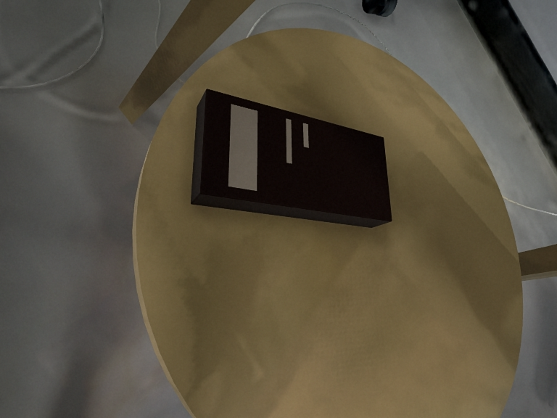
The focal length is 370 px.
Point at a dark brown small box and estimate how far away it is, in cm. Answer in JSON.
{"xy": [236, 138], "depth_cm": 23.5}
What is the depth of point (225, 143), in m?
0.231
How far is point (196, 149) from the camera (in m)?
0.237
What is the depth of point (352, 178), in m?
0.273
